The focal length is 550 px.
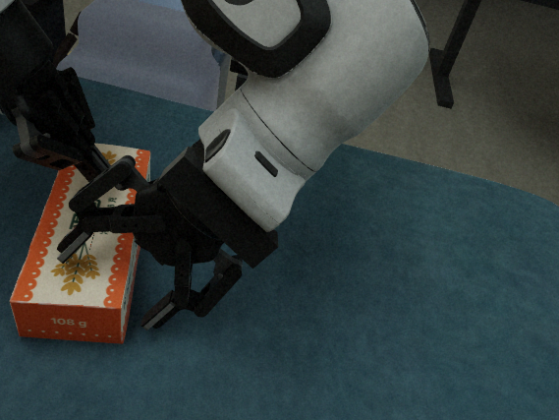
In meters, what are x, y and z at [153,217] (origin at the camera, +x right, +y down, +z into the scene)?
(-0.100, 0.006, 0.438)

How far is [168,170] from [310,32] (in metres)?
0.13

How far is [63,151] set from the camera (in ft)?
1.53

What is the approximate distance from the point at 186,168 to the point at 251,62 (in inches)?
3.40

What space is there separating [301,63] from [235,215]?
0.11 metres

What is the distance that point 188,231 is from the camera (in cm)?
45.0

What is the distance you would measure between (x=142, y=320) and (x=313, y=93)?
0.838ft

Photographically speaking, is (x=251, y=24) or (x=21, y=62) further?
(x=21, y=62)

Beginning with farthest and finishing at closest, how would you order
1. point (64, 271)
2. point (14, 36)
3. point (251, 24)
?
point (64, 271) → point (14, 36) → point (251, 24)

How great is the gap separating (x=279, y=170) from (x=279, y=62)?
0.07m

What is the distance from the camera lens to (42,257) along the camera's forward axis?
0.48m

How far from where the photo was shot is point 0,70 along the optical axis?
42.3 cm

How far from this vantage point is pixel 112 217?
0.44 m

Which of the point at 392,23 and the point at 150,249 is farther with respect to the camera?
the point at 150,249

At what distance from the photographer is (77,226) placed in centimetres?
44.9

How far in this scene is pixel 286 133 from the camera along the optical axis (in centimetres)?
39.1

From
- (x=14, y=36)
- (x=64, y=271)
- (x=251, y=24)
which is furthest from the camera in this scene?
(x=64, y=271)

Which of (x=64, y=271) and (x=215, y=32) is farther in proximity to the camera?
(x=64, y=271)

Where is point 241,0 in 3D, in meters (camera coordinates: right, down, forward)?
(-0.025, -0.135, 0.363)

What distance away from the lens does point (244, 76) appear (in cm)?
89.7

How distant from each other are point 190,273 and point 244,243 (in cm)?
10.8

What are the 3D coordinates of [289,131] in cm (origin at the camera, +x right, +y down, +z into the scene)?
(0.7, -5.5, 39.1)

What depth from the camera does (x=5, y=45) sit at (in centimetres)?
41.7
